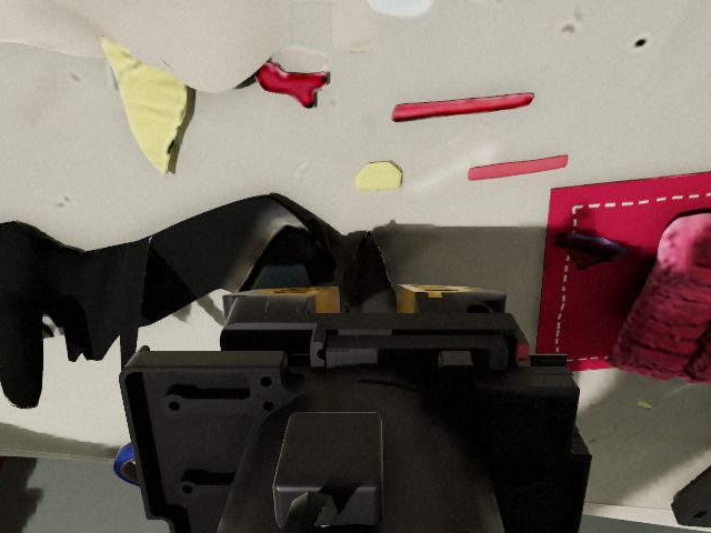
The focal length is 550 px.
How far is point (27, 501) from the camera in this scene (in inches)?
67.16

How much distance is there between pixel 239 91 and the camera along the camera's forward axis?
0.563 ft

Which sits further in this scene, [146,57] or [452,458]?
[146,57]

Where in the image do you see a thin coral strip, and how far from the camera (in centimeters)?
[512,169], 18.4 centimeters

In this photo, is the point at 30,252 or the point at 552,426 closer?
the point at 552,426

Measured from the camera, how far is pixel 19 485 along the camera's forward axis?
1735mm

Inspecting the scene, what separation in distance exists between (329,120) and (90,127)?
77 mm

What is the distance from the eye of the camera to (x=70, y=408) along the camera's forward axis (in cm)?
29.4

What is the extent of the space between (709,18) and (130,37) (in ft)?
0.529

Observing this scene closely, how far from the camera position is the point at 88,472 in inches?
70.55

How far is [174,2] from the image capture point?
146 mm

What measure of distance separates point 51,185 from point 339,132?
0.104 meters

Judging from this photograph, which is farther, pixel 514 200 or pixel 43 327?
pixel 43 327

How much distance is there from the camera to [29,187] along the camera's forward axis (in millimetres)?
199

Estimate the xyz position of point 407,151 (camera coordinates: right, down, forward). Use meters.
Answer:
(0.017, -0.038, 0.184)

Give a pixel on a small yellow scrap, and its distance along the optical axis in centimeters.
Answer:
(144, 99), 17.0 centimeters

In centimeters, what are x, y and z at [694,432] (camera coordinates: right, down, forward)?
(18.7, 9.2, 29.8)

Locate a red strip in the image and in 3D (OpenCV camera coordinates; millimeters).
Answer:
(454, 108), at (31, -49, 170)

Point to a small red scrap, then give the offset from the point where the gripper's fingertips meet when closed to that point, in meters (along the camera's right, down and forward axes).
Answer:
[274,83], offset (-0.030, -0.070, -0.051)

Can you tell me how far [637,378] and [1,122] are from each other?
28.3 centimetres

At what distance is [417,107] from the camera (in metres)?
0.171
